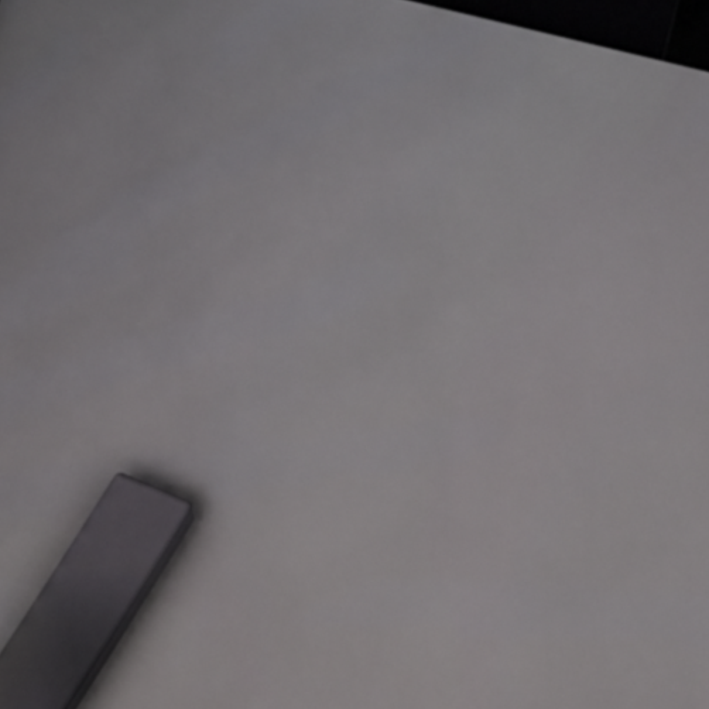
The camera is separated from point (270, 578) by 53.9 centimeters.
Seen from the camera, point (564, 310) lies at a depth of 56.3 centimeters.
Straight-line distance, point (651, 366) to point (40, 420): 13.4 centimeters.
